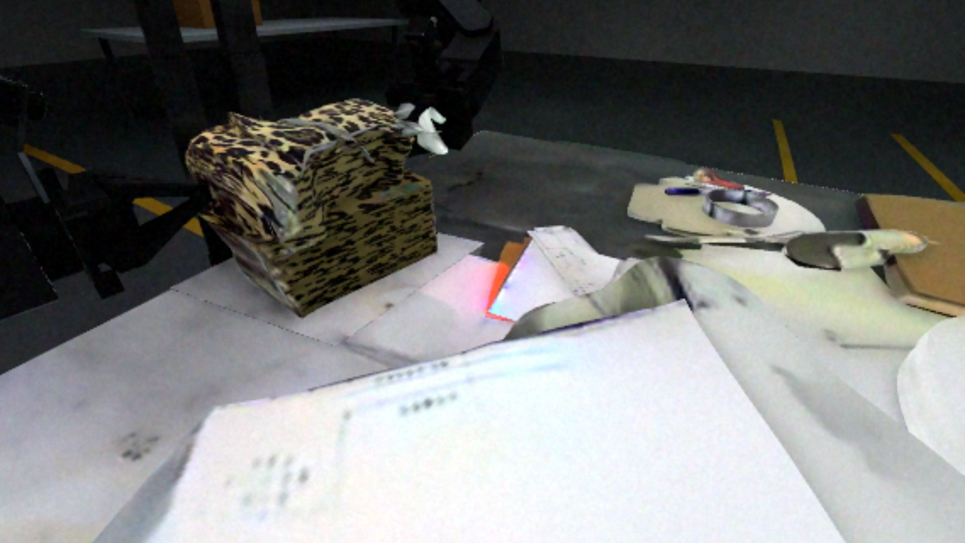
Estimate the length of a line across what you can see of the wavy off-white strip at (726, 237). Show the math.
True size: about 17.2 cm
Opposite edges: (647, 239), (793, 236)
Size in the image = sqrt((793 - 647)^2 + (239 - 236)^2) = 146 px
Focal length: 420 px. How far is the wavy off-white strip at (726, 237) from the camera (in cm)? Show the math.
Depth = focal length * true size / size in the image = 420 * 17.2 / 146 = 49.5 cm
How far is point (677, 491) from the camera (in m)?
0.126
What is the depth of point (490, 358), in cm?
17.6
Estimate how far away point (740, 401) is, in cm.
14.5
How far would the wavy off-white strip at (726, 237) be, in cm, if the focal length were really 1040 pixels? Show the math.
Depth = focal length * true size / size in the image = 1040 * 17.2 / 146 = 122.5 cm
